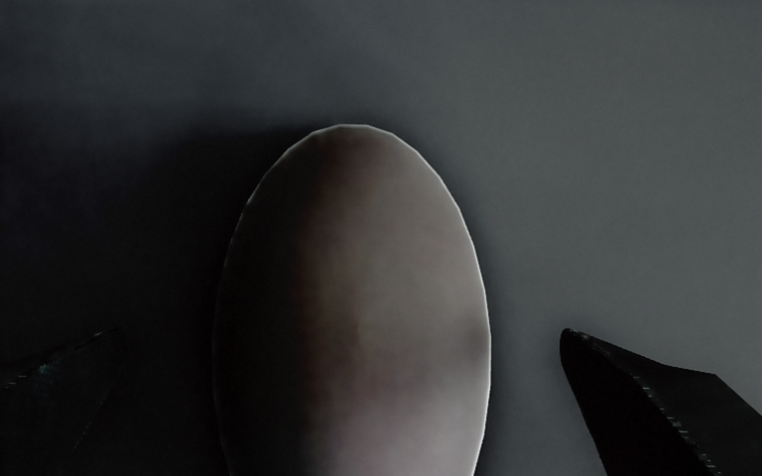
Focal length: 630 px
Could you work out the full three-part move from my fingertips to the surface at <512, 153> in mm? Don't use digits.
right by forty-one millimetres, up by thirty-four millimetres, forward by thirty-four millimetres
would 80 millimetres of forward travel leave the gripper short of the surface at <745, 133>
no
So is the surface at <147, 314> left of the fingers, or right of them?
left
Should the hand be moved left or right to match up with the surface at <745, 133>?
right
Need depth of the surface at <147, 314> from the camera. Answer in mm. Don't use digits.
one hundred forty-six millimetres
